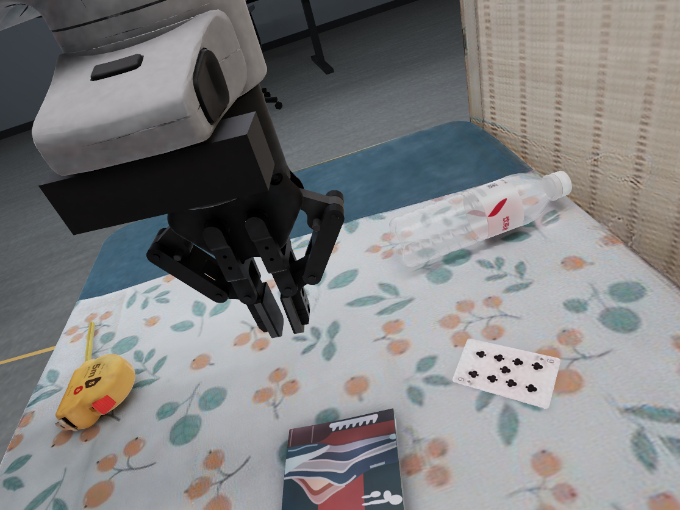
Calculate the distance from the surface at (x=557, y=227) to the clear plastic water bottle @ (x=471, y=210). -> about 11.5 cm
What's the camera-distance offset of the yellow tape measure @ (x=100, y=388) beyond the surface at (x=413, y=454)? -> about 10.4 cm
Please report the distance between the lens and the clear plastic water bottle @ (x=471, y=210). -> about 54.8 cm
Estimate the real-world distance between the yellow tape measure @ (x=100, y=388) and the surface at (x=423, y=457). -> about 34.2 cm
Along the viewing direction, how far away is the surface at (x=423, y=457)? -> about 38.9 cm
